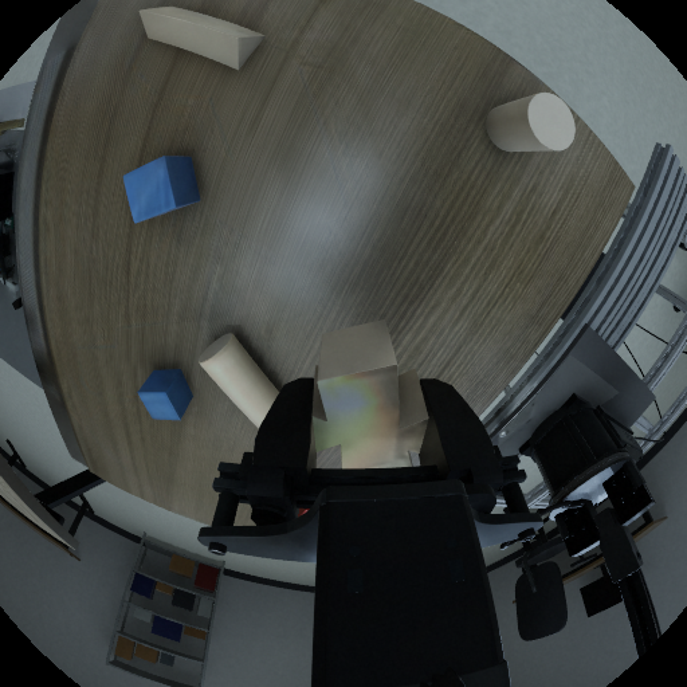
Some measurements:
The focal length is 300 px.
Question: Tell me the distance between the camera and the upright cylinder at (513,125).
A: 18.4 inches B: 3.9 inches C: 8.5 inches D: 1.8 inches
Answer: B: 3.9 inches

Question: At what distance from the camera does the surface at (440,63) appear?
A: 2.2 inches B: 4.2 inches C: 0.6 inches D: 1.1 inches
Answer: B: 4.2 inches

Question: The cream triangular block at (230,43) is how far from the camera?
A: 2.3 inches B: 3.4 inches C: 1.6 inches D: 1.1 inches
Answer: B: 3.4 inches

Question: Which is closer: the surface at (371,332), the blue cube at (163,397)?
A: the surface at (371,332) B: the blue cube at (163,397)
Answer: A: the surface at (371,332)

